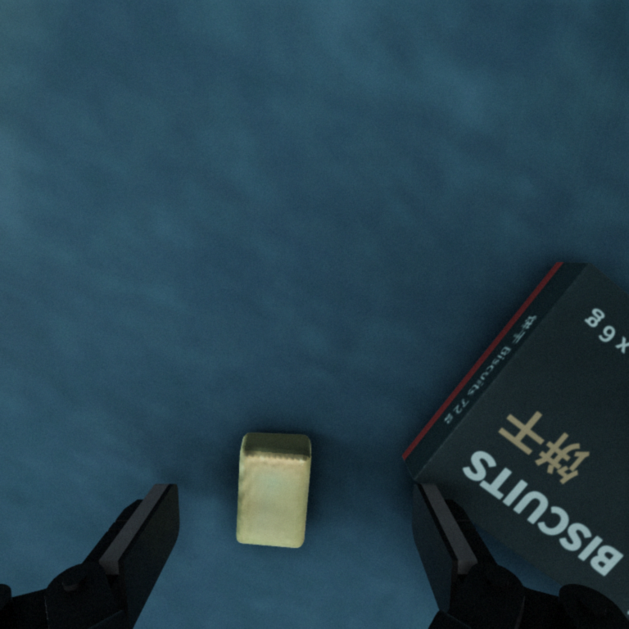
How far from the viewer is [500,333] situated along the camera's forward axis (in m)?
0.141

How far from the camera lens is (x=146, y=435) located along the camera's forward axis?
147 millimetres

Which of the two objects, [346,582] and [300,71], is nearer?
[300,71]

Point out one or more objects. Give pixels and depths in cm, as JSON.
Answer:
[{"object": "yellow block", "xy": [281, 504], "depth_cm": 13.3}]

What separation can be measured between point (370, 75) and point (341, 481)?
0.154 m

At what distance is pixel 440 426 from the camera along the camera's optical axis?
13.8 centimetres

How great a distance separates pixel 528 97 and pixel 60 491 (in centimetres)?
23.5

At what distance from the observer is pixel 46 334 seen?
0.461 feet

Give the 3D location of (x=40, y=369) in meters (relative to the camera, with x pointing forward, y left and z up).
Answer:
(0.143, 0.106, -0.021)

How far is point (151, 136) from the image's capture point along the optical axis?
5.13 inches

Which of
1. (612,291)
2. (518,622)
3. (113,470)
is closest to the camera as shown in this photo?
(518,622)

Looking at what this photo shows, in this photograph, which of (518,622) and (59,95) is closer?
(518,622)

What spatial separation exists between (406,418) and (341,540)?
0.198 feet

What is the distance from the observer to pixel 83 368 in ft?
0.468

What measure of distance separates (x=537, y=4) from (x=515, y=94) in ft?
0.095

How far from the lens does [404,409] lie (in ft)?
0.482

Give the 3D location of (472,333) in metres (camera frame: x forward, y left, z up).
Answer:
(0.143, -0.062, -0.007)

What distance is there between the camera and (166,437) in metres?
0.147
